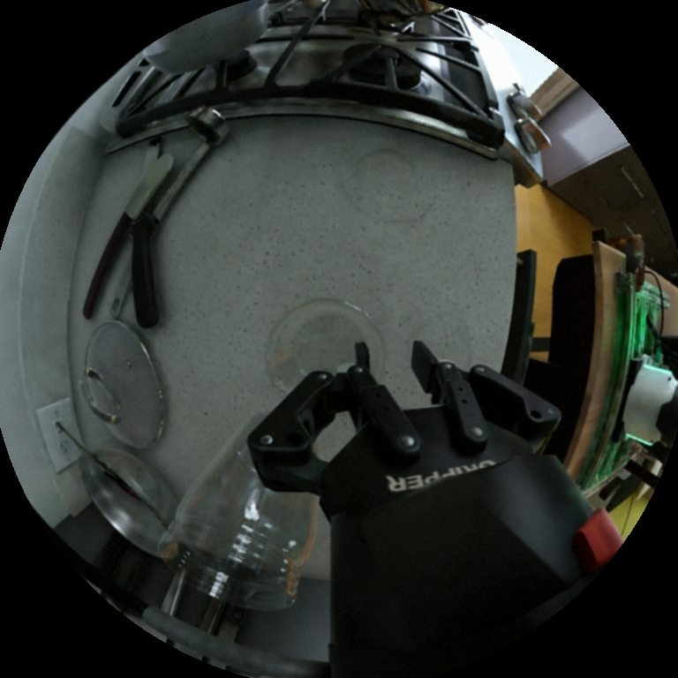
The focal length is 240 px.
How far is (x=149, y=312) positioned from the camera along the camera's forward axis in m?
0.196

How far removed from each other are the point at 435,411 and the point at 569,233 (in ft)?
6.612

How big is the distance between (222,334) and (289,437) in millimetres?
174

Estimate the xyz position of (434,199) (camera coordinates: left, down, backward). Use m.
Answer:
(-0.097, -0.141, -0.203)

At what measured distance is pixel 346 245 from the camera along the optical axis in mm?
209

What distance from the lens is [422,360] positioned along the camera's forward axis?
147 mm

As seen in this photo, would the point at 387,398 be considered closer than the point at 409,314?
Yes

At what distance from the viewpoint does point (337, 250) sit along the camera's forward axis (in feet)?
0.688

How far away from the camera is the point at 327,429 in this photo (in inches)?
9.02

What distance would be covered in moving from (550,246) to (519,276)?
1187 mm

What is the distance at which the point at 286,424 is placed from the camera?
8.4cm

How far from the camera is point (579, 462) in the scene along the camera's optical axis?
0.916 feet

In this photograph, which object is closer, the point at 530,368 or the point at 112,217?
the point at 112,217

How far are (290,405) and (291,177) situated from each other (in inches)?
8.57

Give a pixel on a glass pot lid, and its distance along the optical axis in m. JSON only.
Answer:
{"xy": [128, 404], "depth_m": 0.204}

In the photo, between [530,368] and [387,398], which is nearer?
[387,398]

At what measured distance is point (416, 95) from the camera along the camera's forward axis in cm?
14.7

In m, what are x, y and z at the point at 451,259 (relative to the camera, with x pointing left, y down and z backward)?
(-0.110, -0.077, -0.210)

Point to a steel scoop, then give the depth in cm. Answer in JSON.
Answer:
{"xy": [219, 126], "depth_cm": 15.9}
